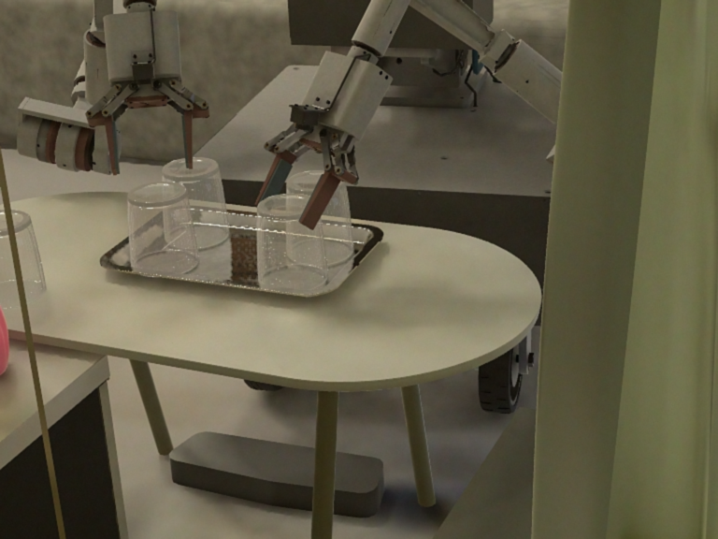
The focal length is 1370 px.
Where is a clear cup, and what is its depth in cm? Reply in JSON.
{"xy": [154, 202], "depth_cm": 156.8}
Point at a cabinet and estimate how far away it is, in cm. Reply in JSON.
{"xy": [120, 501], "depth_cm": 154.0}
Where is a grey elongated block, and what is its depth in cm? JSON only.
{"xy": [219, 459], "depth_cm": 190.9}
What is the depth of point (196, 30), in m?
2.938
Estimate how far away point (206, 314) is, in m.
1.511
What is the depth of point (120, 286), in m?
1.588
